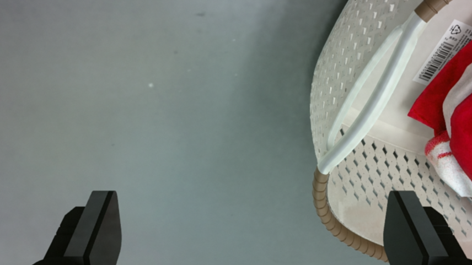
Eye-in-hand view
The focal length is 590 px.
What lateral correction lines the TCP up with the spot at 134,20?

With respect to the gripper tips, the lateral displacement of the spot at 134,20 is 89 mm left.

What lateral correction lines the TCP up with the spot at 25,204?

With respect to the gripper tips, the lateral displacement of the spot at 25,204 is 215 mm left.

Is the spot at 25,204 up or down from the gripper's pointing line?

In the gripper's own frame, the vertical direction toward the spot at 25,204 is down.

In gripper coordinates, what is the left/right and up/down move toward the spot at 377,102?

Aligning the claw with the spot at 377,102 in the end effector's frame takes 74 mm right and 21 mm down.

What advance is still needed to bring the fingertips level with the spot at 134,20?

Depth-wise, along the approach, the spot at 134,20 lies in front of the fingers by 310 mm.

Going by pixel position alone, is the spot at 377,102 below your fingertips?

No.

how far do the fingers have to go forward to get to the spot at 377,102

Counting only the direction the gripper points, the spot at 377,102 is ahead of the jaw tips by 145 mm.

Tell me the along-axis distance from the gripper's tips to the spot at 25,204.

Only counting the approach direction, the spot at 25,204 is forward of the fingertip plane by 331 mm.

